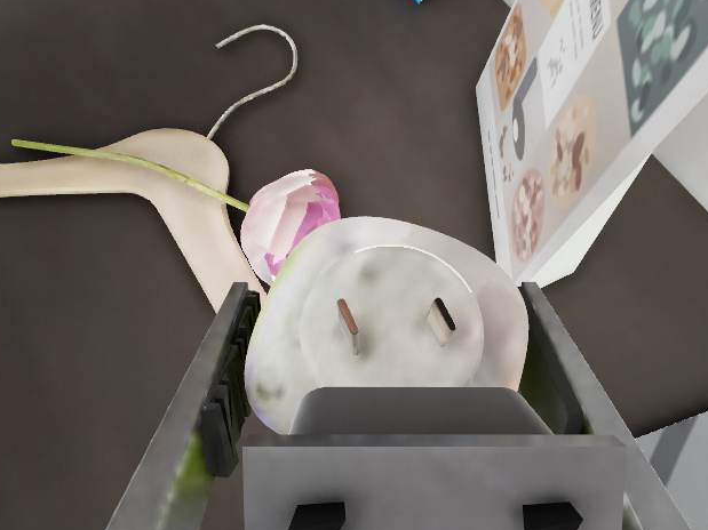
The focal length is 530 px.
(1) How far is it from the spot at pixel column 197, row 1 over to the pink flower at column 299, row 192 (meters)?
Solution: 0.191 m
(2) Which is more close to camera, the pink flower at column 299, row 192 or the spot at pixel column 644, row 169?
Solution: the pink flower at column 299, row 192
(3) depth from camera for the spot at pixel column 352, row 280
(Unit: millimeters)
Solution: 106 mm
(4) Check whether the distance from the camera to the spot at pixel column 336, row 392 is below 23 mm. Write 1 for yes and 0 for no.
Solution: 0
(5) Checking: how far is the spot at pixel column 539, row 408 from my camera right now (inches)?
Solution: 4.6 in
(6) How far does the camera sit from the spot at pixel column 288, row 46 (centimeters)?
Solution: 33.7 cm
